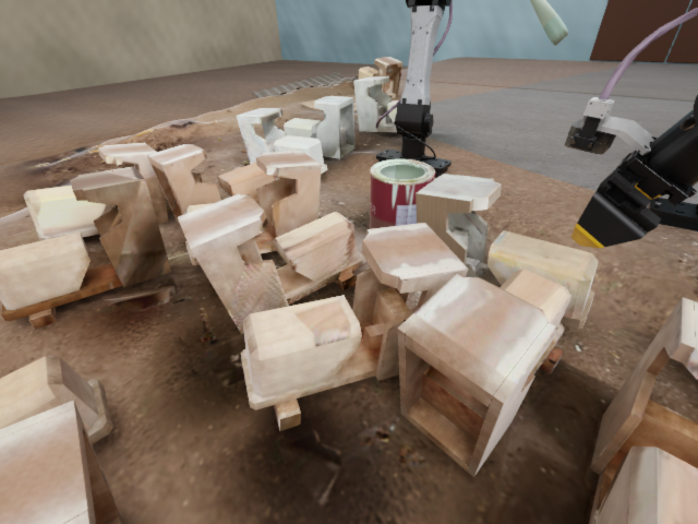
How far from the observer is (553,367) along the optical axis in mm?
441

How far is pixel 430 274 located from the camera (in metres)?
0.358

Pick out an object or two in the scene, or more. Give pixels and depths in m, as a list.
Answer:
- white toy vehicle [336, 134]: 1.049 m
- unpainted wooden toy vehicle [273, 352]: 0.355 m

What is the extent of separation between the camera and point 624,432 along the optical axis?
0.314 meters

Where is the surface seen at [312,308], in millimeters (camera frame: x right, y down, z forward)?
(-42, 54, 403)

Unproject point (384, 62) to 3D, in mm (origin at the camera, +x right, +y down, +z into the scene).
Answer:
(167, -938, 1636)

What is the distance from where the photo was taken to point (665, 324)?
329 millimetres

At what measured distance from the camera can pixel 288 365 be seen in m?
0.371

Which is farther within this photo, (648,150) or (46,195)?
(46,195)

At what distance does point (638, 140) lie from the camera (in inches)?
13.77

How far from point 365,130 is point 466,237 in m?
0.788

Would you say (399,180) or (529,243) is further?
(399,180)

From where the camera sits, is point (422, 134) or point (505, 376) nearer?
point (505, 376)

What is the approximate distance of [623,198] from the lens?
34.2 centimetres

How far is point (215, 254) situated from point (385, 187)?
313 millimetres

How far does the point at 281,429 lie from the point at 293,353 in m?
0.104

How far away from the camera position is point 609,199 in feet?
1.134

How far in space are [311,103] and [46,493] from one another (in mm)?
1684
